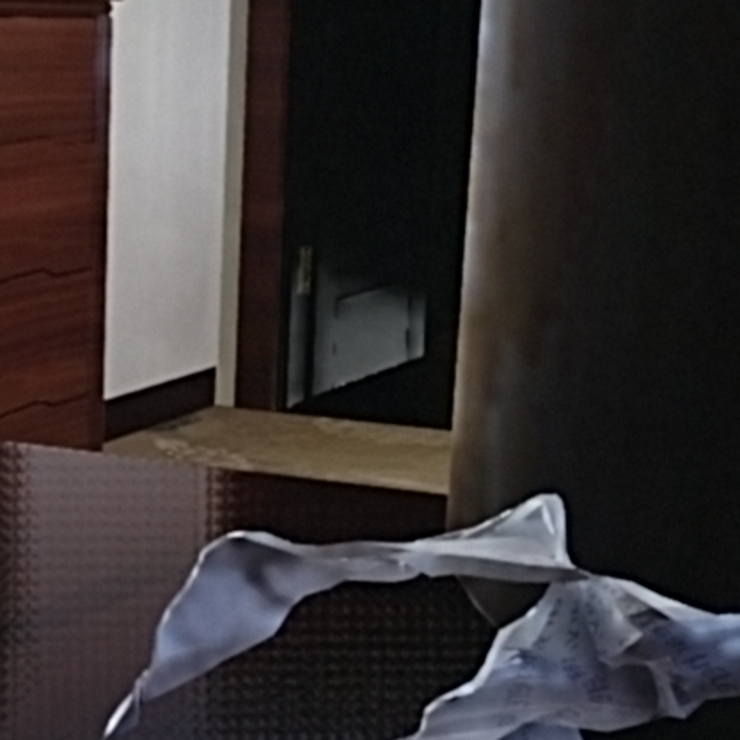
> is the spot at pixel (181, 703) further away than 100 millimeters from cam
yes
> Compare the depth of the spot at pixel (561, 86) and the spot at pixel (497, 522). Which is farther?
the spot at pixel (561, 86)
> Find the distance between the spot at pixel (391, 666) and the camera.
352 millimeters
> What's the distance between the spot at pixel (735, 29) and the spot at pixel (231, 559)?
92 millimeters
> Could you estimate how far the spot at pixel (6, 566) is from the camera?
400 millimeters
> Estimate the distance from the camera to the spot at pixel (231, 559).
204 millimeters
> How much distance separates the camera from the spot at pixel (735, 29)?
265 millimeters
